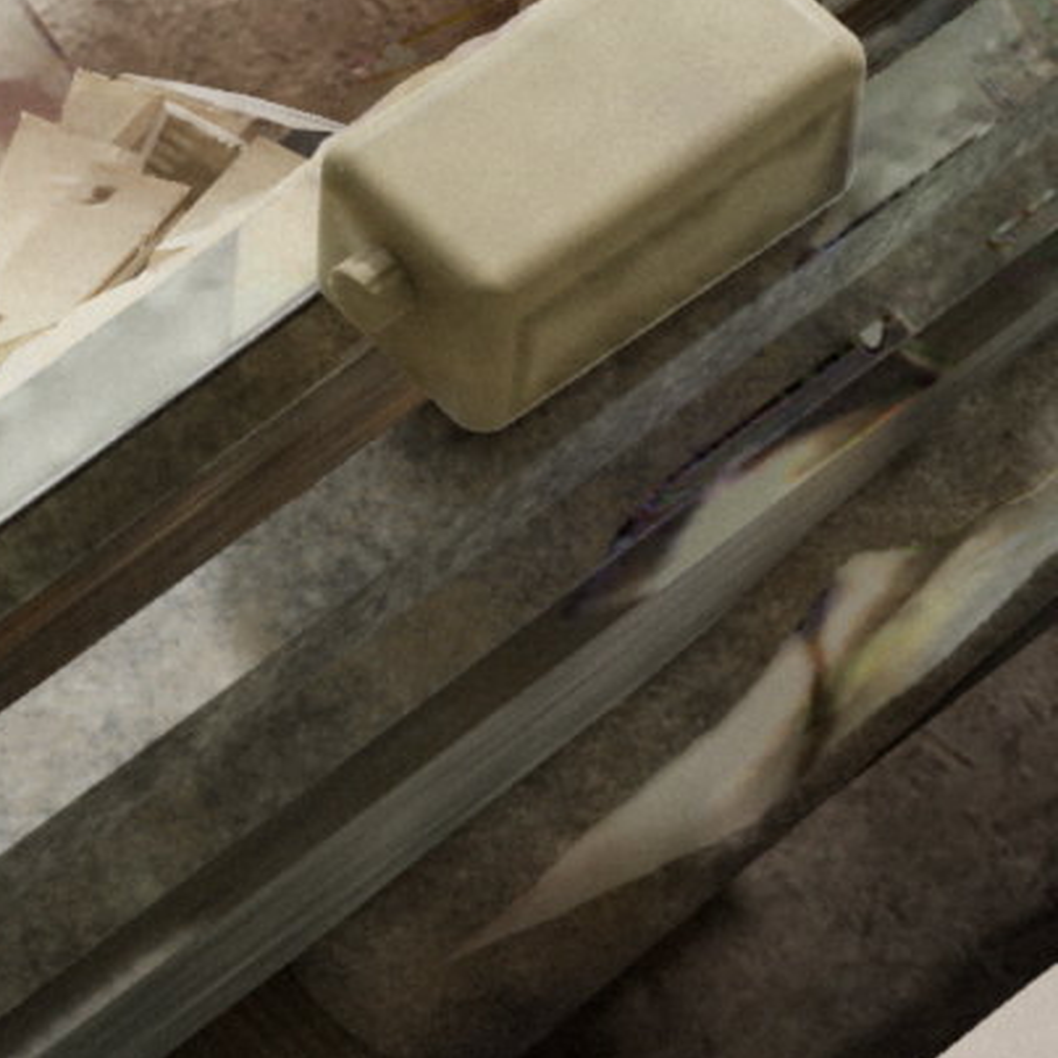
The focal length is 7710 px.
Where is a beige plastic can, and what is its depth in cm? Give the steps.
Position in the image: (715, 98)
Endpoints: (357, 326), (823, 10)
Span in the image = √((823 − 357)² + (326 − 10)²) = 563 px
Real span ≈ 30.7 cm
Distance = focal length × real span ÷ span in the image = 7710 × 30.7 ÷ 563 = 420.4 cm
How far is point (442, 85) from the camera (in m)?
4.085
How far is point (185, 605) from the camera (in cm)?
407.1
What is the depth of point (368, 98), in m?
4.981
